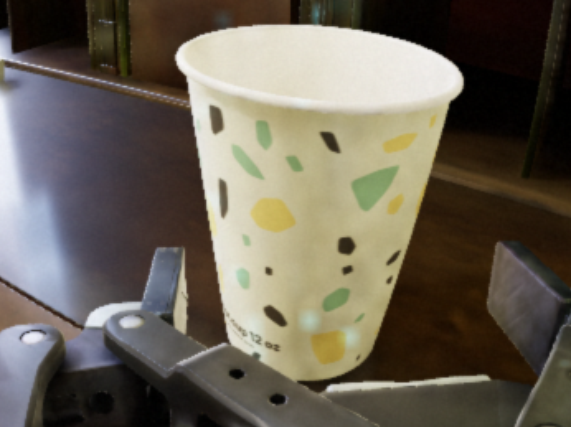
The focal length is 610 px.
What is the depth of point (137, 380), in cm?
11.2
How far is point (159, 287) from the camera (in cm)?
13.5
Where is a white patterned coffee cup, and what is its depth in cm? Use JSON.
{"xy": [337, 173], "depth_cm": 16.2}
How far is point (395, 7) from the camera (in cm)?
42.0
